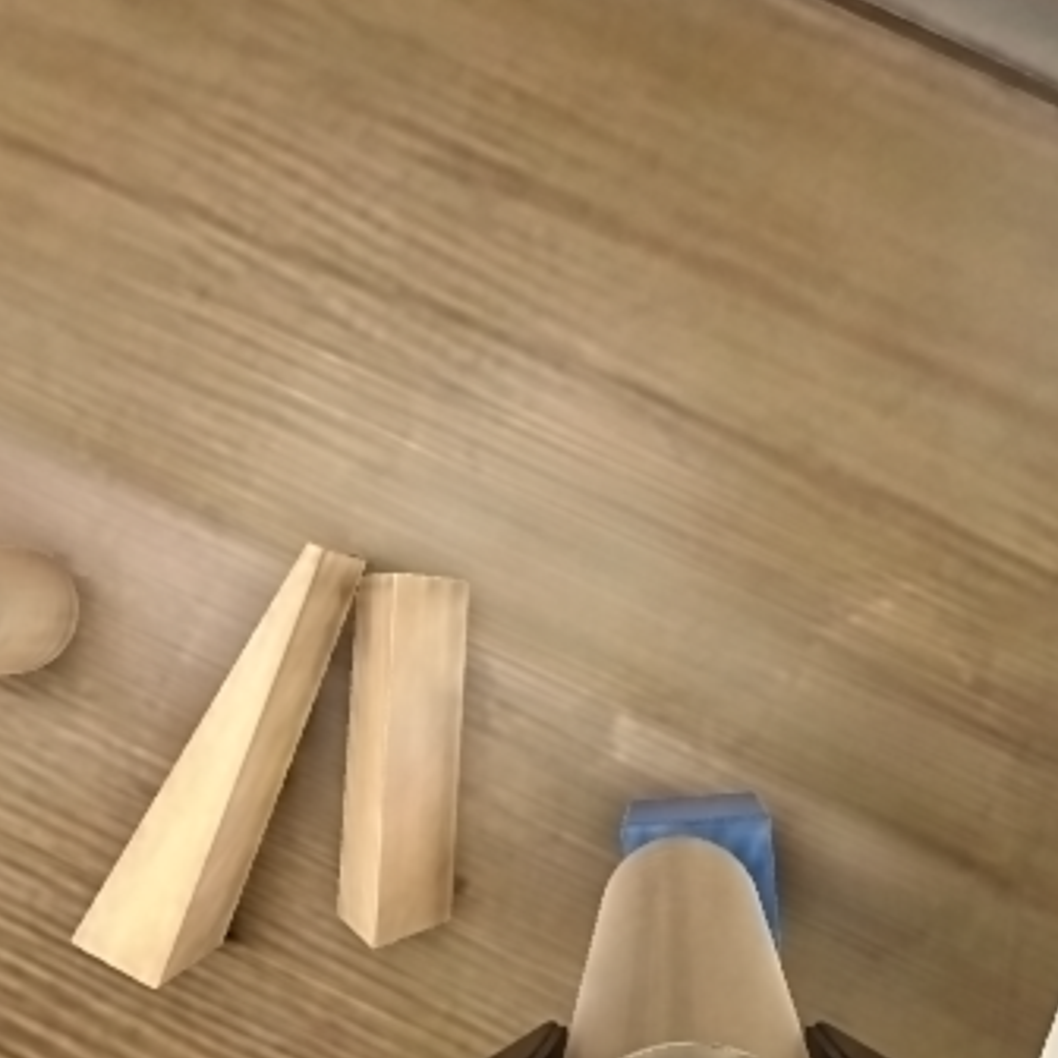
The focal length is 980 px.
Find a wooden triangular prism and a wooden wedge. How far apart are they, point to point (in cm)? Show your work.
Wooden triangular prism: at (385, 735), depth ≈ 20.0 cm
Wooden wedge: at (190, 889), depth ≈ 19.2 cm
Difference across the image ≈ 4.6 cm
Depth difference = 20.0 − 19.2 = 0.8 cm
Total distance = √(difference across the image² + depth difference²) = √(4.6² + 0.8²) = 4.7 cm
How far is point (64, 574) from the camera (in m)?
0.22
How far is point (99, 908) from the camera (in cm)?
19.2
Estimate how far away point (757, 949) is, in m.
0.13
